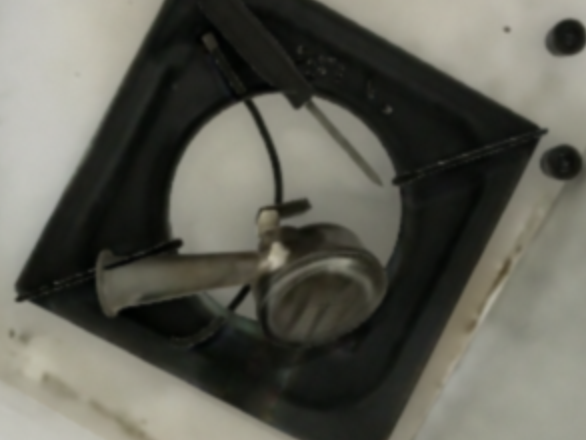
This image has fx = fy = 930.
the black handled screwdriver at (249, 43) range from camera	20 inches.
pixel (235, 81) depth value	20 inches.
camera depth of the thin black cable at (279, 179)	20 inches.
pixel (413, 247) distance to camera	21 inches.
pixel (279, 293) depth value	18 inches.
